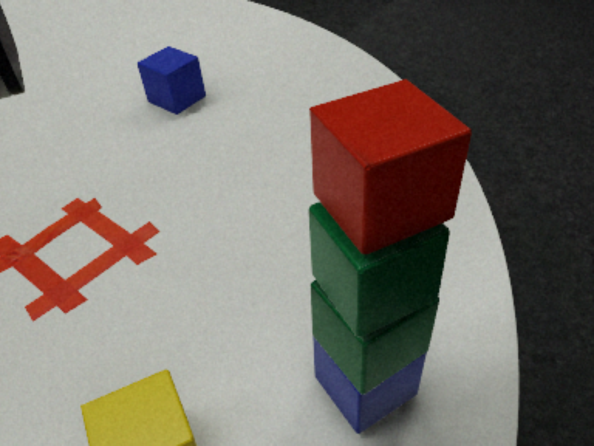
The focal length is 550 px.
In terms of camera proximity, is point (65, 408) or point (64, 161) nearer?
point (65, 408)

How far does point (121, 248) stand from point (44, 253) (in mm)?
63

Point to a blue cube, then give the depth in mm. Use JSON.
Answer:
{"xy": [166, 68], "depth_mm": 581}

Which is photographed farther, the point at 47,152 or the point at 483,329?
the point at 47,152

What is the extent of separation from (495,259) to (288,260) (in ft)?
0.54

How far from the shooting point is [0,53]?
0.235 ft

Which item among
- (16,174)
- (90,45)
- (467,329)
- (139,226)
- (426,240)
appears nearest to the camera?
(426,240)

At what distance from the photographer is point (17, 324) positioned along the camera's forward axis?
412mm

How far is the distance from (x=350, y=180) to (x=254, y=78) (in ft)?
1.55

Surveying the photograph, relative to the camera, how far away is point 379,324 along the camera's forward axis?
0.26 metres

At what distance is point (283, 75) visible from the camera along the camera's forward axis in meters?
0.66

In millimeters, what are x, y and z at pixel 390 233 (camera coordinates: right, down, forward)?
(40, 4, 232)

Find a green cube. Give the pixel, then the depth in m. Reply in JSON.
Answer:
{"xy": [410, 270], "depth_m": 0.248}

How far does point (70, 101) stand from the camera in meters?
0.64

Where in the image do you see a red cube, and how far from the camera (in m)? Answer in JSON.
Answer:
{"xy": [413, 141], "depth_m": 0.211}

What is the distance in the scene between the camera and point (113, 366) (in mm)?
381

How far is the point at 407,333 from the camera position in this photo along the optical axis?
0.924 ft

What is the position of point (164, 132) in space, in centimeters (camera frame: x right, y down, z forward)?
(-13.8, -9.5, 58.4)

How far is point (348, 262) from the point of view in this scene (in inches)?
9.37

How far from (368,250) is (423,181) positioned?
0.04 metres
